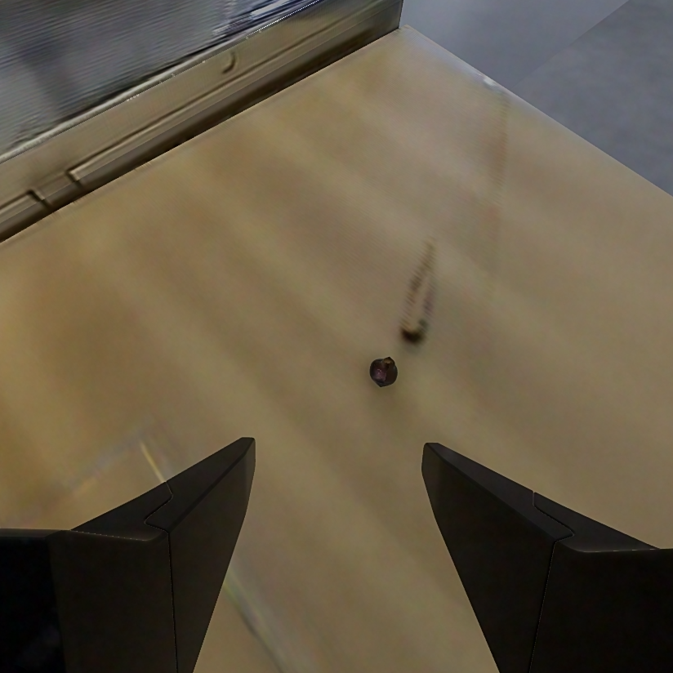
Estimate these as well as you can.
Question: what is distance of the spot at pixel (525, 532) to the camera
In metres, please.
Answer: 0.063 metres.

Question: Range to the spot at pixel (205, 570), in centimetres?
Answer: 6.7 centimetres.

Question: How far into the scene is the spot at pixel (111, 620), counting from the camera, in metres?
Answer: 0.040 metres.

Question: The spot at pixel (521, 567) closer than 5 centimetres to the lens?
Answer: No.

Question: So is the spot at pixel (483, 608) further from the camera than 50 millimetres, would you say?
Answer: Yes.

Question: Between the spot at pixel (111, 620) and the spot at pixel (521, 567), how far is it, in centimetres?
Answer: 6.5 centimetres.

